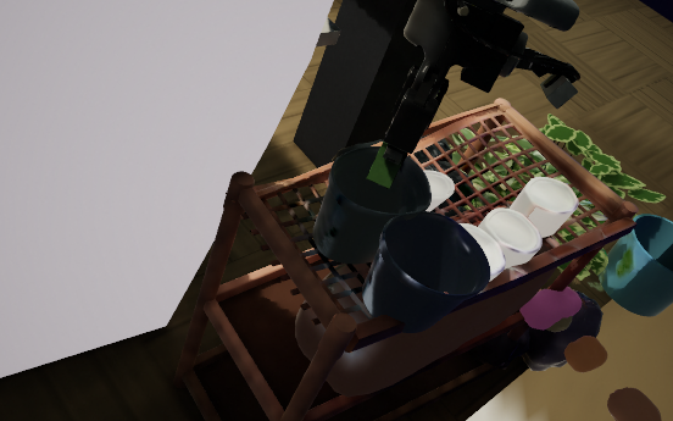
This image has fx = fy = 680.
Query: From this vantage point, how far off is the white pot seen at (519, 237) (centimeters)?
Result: 65.2
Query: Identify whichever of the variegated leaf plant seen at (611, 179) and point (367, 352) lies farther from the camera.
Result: variegated leaf plant seen at (611, 179)
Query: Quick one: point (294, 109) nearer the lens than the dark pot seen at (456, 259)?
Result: No
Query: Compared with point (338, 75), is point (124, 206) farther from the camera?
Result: No
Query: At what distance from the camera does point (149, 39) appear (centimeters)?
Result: 40.3
